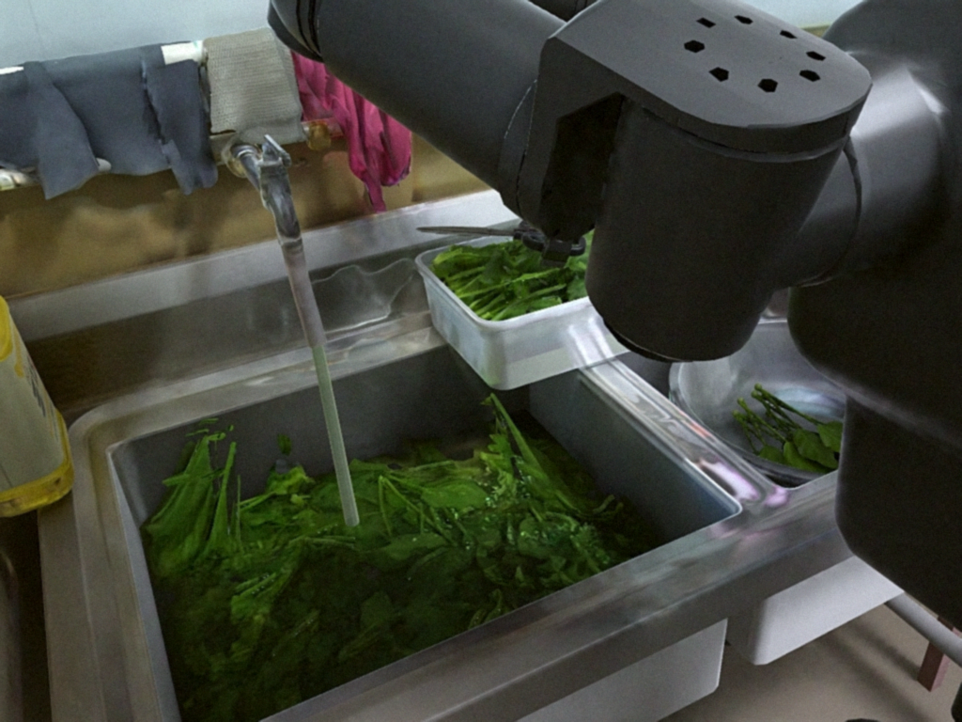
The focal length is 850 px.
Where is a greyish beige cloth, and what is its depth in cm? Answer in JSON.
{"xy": [250, 82], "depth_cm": 85.3}
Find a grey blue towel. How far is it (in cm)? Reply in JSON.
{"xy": [83, 108], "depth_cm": 80.8}
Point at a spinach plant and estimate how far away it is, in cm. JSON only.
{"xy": [830, 437], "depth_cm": 112.9}
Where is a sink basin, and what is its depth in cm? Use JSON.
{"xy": [408, 386], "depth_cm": 104.6}
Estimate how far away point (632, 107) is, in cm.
32.2
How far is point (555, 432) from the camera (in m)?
1.09
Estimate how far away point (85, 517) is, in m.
0.80
